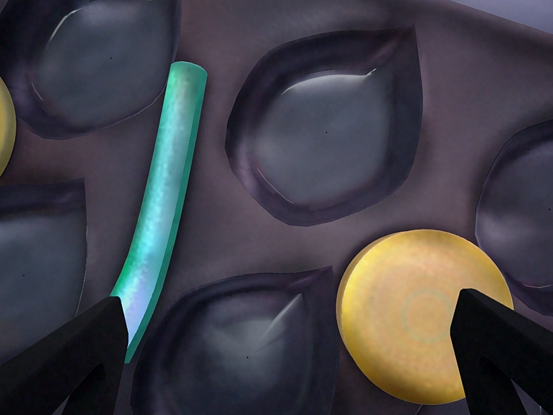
Input: depth from camera for the surface at (466, 193)
(in inches) Round it.
Output: 7 inches
Input: Find which of the surface at (159, 285) and the surface at (275, 91) lies farther from the camera.
Output: the surface at (275, 91)
Input: Say the depth of the green rod at (179, 131). (in inches) Round it.
Output: 6 inches
Input: Say the depth of the surface at (186, 21). (in inches) Round it.
Output: 7 inches
Input: Give the depth of the surface at (244, 281) relative to the camera. (in inches) Round it.
Output: 7 inches
Input: Estimate, in the real 3D scene, the distance from the green rod at (179, 131) to the surface at (466, 193). (in inches) Round it.
Output: 4 inches
Input: For the log: distance between the surface at (275, 91) and the surface at (303, 310)? (in inches) Round it.
Output: 4 inches
